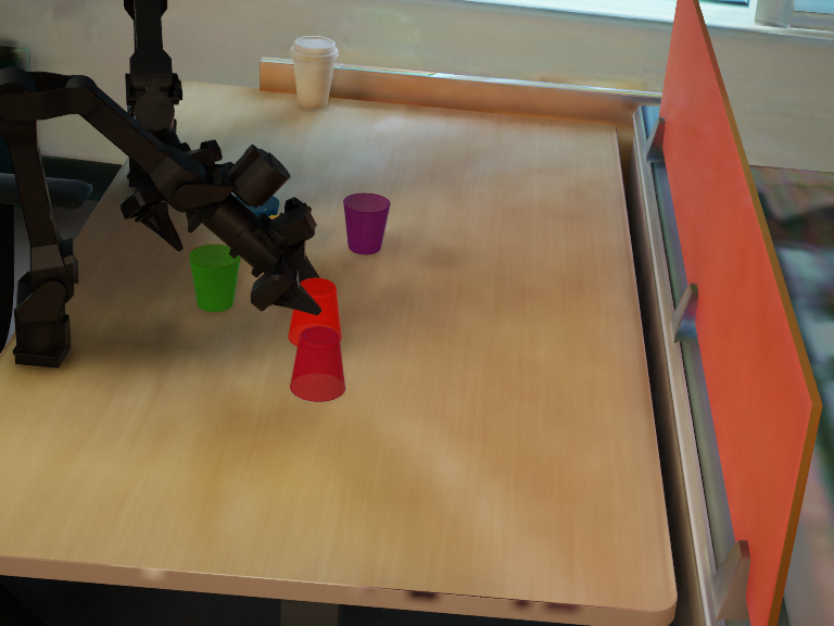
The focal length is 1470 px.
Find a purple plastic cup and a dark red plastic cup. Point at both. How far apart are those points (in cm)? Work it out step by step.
Purple plastic cup: at (365, 211), depth: about 242.6 cm
Dark red plastic cup: at (310, 375), depth: about 198.3 cm
Gap across the image: about 25.8 cm
Depth gap = 242.6 - 198.3 = 44.3 cm
Straight-line distance = sqrt(gap across the image^2 + depth gap^2) = sqrt(25.8^2 + 44.3^2) = 51.3 cm
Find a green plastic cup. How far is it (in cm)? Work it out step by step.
Pixel: (218, 293)
Opposite edges: (215, 244), (215, 311)
Size in pixels = 311 - 244 = 67 px
Actual size: about 10.3 cm
Depth = focal length * actual size / size in pixels = 1470 * 10.3 / 67 = 226.0 cm
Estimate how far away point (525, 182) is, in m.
2.710
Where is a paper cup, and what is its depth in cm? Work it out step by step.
Pixel: (317, 92)
Opposite edges: (295, 83), (331, 83)
Size in pixels = 331 - 295 = 36 px
Actual size: about 7.1 cm
Depth = focal length * actual size / size in pixels = 1470 * 7.1 / 36 = 289.9 cm
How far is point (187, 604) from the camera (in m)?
2.724
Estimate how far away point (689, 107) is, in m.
2.378
